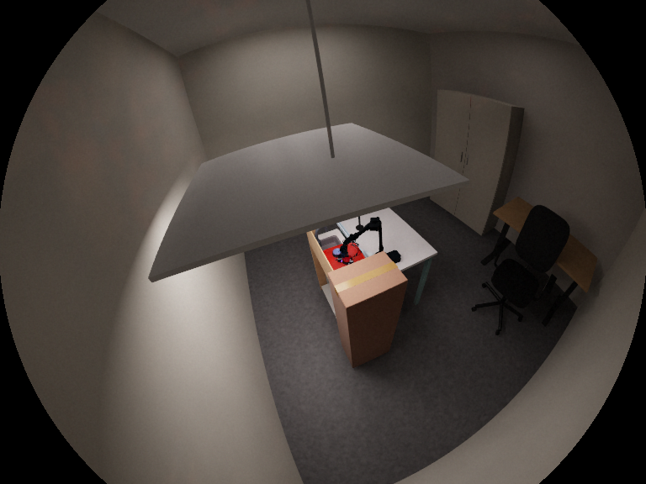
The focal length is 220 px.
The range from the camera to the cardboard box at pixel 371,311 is 1.13 meters.
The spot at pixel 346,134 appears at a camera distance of 1.18 meters.
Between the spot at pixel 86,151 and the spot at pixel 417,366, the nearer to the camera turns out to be the spot at pixel 86,151.
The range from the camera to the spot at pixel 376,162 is 0.80 meters.
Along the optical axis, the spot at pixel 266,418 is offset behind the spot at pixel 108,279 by 0.73 meters.
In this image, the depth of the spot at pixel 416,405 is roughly 1.34 meters.
